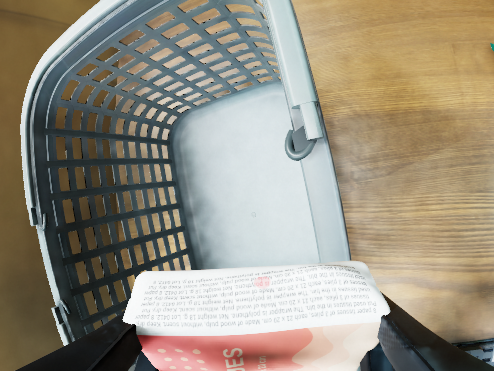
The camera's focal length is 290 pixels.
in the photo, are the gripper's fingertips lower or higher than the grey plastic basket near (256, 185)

lower

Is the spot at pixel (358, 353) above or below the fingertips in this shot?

below

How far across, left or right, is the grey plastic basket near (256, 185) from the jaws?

1.3 cm to the left

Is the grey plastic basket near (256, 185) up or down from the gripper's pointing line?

down

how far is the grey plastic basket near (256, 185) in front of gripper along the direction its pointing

31.9 cm

